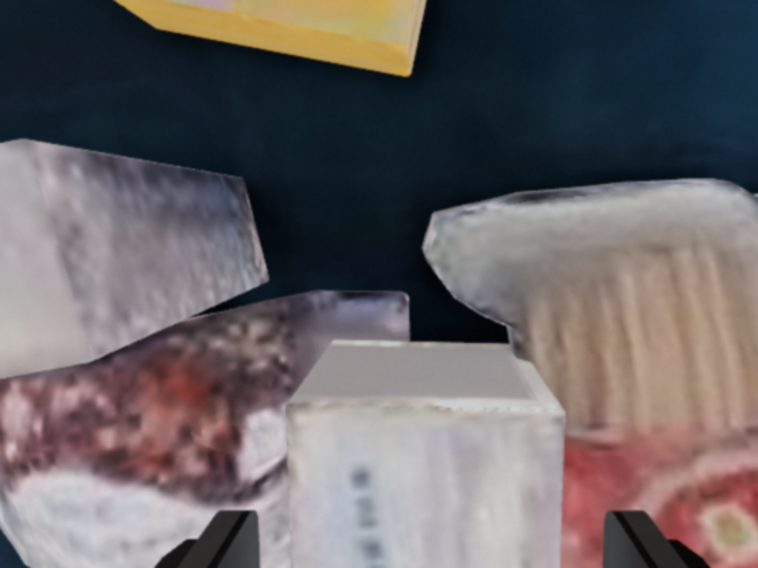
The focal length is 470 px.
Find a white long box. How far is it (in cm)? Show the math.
Location: (415, 468)
Endpoints: (290, 521), (561, 521)
Apparent span = 561 - 290 = 271 px
Actual span ≈ 5.4 cm
Distance = focal length · actual span / apparent span = 470 · 5.4 / 271 = 9.4 cm
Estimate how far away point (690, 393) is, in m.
0.113
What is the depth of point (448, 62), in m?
0.128
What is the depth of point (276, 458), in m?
0.137
